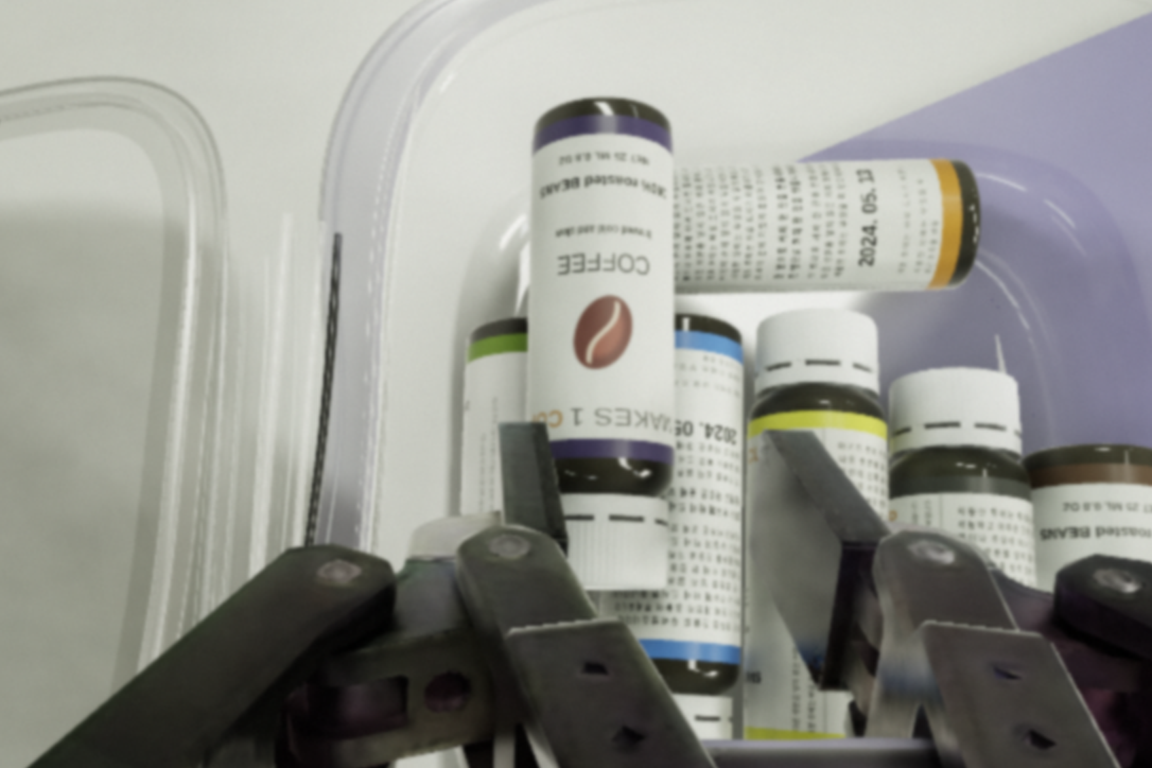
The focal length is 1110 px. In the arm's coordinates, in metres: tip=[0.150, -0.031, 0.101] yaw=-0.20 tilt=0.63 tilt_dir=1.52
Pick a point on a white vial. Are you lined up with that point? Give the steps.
White vial: pixel (621, 214)
Going straight down, the gripper lands at: (643, 500)
Offset right in the image ≈ -0.003 m
Offset up in the image ≈ 0.042 m
Image right, in the arm's axes = (cos(yaw), sin(yaw)) = (cos(-0.20), sin(-0.20)) = (0.980, -0.199)
Image up, in the arm's axes = (-sin(yaw), cos(yaw)) = (0.199, 0.980)
Move = offset right · image right + offset up · image up = -0.003 · (0.980, -0.199) + 0.042 · (0.199, 0.980) = (0.005, 0.042) m
Goal = tip + move = (0.150, -0.031) + (0.005, 0.042) = (0.155, 0.011) m
Distance to move = √(0.005² + 0.042²) = 0.042 m
Lined up (within 0.02 m)? 0.042 ≥ 0.02, so no
